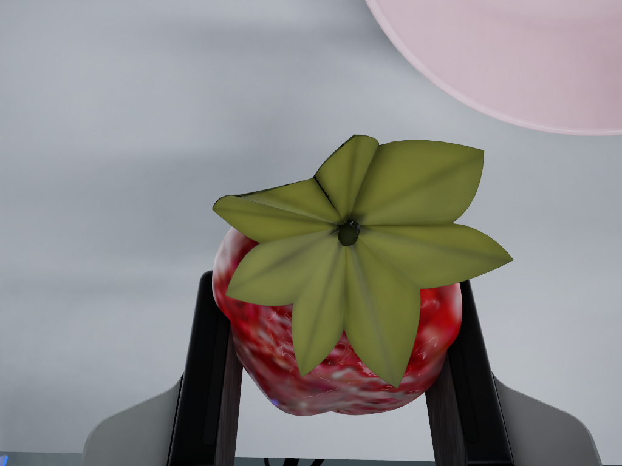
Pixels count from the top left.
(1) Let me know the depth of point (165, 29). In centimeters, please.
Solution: 18.0 cm.
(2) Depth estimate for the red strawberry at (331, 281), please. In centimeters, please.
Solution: 8.7 cm.
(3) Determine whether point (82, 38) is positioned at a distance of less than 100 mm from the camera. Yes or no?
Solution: No.
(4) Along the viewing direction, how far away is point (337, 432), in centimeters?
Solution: 31.7 cm.
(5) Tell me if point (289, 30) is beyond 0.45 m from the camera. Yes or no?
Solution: No.
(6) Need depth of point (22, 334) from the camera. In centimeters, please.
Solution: 27.0 cm.
